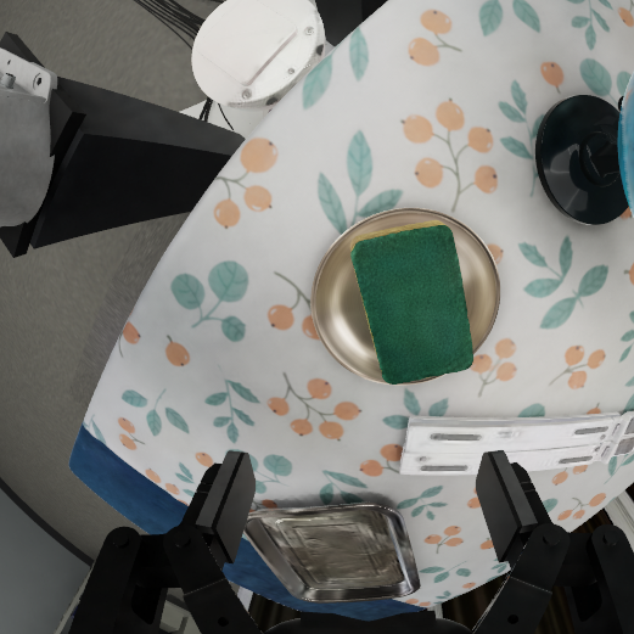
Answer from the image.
Checking: how far is the white folding laptop stand located at 544,443 from my camera right now?
A) 43.5 cm
B) 27.0 cm
Answer: B
Checking: how far is the green sponge located at 410,348 from my camera right now?
A) 23.5 cm
B) 92.2 cm
C) 46.6 cm
D) 182.5 cm
Answer: A
Checking: how far is pixel 177,124 from my camera right now?
A) 48.8 cm
B) 199.6 cm
C) 98.7 cm
Answer: A
